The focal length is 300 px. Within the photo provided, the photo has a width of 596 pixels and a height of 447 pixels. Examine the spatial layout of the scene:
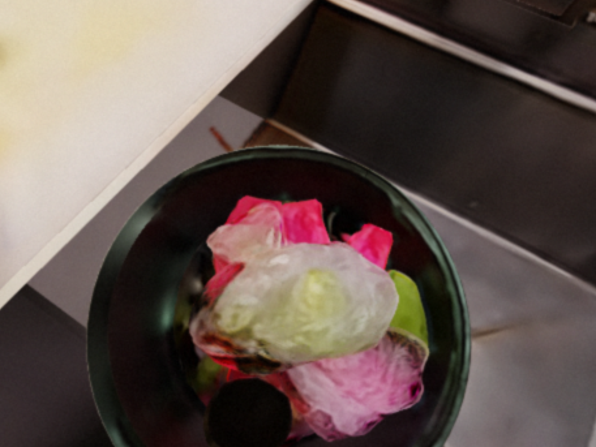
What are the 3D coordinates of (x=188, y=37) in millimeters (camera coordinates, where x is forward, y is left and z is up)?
(198, 72, 117)

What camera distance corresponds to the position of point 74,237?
0.332 meters

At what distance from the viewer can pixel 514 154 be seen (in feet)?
0.887

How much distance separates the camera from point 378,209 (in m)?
0.237

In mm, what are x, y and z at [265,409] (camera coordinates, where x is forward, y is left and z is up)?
(223, 27, -150)

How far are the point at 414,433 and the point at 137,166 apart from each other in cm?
21.5

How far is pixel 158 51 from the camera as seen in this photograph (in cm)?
18.9

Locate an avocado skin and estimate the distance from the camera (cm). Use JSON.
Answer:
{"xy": [260, 415], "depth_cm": 22.1}

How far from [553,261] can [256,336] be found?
358 millimetres

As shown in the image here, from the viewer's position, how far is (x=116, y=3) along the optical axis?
0.679ft

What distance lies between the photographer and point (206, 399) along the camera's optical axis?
0.244 m

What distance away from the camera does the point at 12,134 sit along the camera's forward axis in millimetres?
151

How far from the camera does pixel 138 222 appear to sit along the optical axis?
0.193 metres

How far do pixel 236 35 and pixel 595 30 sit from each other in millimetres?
203

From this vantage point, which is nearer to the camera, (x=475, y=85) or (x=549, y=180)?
(x=475, y=85)

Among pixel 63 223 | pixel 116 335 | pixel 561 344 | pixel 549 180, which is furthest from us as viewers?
pixel 561 344

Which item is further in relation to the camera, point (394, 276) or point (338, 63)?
point (338, 63)

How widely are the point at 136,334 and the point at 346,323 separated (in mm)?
156
